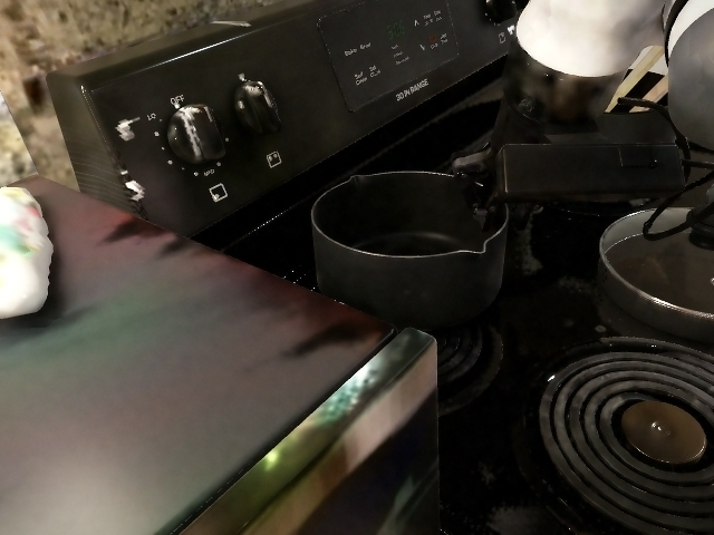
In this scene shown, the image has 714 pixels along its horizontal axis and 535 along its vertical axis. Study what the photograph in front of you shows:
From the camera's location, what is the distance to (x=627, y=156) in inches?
16.10

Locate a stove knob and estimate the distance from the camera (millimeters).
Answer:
[191,143], 480 millimeters

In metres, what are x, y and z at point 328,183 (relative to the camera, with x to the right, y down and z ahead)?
(-0.034, -0.102, 0.686)

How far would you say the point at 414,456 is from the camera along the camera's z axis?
0.862 feet

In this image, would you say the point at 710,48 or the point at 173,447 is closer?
the point at 173,447

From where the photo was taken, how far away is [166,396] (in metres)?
0.231

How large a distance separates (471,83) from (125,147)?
2.078 feet

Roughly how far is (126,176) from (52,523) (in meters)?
0.322

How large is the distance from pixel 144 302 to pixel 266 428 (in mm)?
111

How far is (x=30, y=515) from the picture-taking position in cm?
19.2

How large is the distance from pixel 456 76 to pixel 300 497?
0.681 meters

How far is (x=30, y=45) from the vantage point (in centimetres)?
46.2

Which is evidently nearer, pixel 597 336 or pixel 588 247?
pixel 597 336

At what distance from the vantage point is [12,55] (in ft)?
1.491

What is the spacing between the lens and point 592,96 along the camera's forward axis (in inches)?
16.01

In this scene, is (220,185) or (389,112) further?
(389,112)

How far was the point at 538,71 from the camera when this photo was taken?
0.402m

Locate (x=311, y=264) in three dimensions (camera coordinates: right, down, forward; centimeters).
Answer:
(-5.4, -0.3, 67.1)
